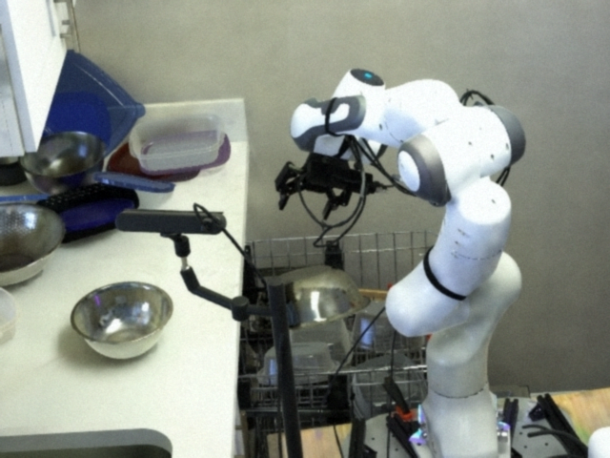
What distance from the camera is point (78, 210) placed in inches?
140.15

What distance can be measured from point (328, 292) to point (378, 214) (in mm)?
355

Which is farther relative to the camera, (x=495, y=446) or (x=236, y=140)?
(x=236, y=140)

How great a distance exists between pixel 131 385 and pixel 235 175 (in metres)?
0.755

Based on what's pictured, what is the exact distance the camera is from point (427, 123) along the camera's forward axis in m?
2.642

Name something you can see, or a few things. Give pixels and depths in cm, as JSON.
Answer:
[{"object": "silver bowl", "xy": [129, 304], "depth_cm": 323.0}, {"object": "cabinet door", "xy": [33, 18], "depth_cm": 297.2}, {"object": "purple lid", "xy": [223, 156], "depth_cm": 368.1}]

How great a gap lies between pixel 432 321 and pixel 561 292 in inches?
52.76

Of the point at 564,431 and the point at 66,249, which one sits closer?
the point at 564,431

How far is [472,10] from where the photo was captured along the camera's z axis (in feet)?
11.870

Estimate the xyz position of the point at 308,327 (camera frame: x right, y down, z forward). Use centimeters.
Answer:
(0.7, 22.1, 361.2)

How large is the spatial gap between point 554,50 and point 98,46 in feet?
3.400

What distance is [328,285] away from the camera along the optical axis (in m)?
3.656

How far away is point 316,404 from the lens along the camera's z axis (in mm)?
4028

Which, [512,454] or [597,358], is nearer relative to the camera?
[512,454]

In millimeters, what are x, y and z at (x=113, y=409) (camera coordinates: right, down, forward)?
(-357, 338, 3020)

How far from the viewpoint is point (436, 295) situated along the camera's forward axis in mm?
2755

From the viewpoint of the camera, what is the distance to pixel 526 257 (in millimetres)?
3996

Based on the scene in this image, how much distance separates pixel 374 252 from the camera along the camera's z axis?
3.989 meters
